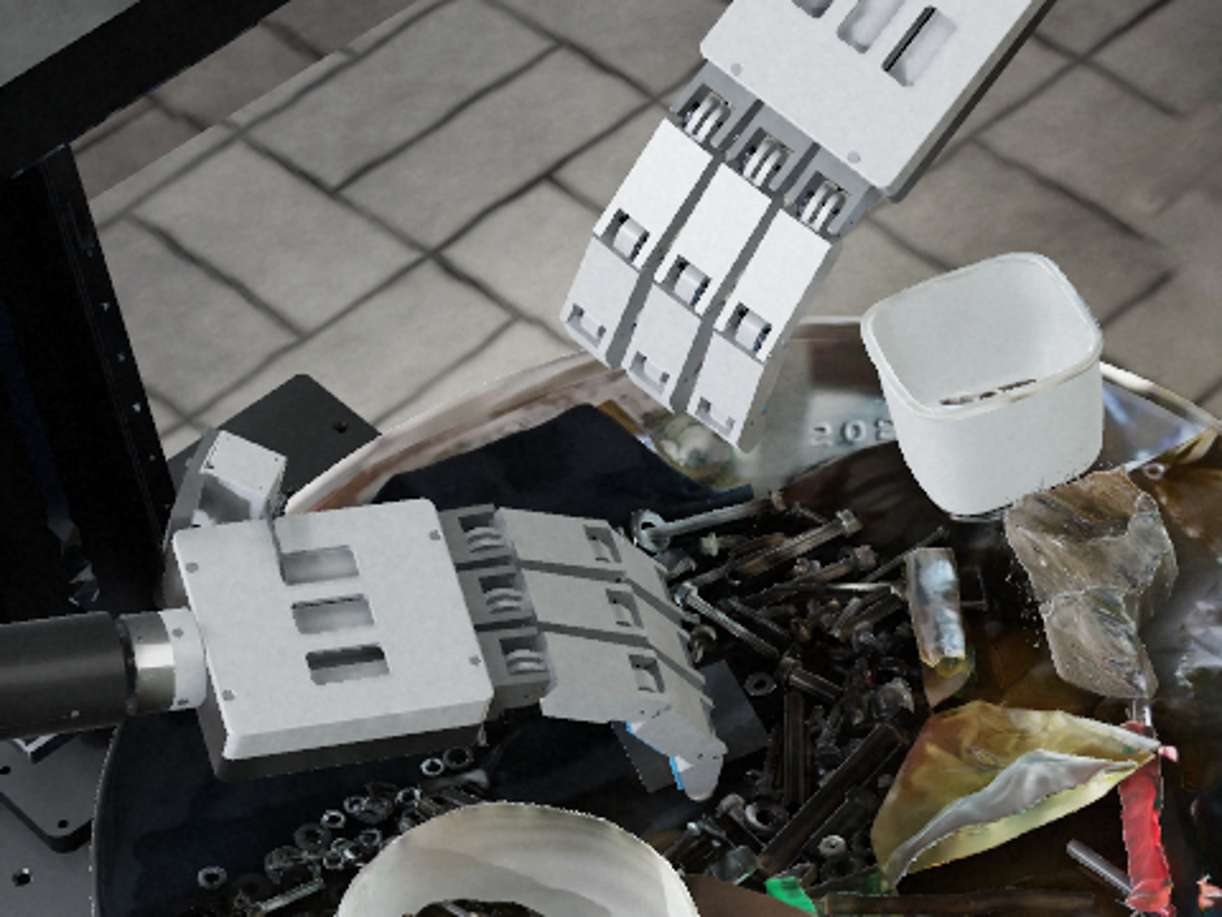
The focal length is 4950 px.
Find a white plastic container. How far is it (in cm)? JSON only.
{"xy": [976, 457], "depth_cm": 222.8}
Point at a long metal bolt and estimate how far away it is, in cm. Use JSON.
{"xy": [663, 536], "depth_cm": 226.8}
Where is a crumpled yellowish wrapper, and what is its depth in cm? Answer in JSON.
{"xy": [1039, 760], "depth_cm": 210.8}
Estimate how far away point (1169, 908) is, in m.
2.08
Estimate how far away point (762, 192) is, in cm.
204.5
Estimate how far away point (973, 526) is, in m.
2.25
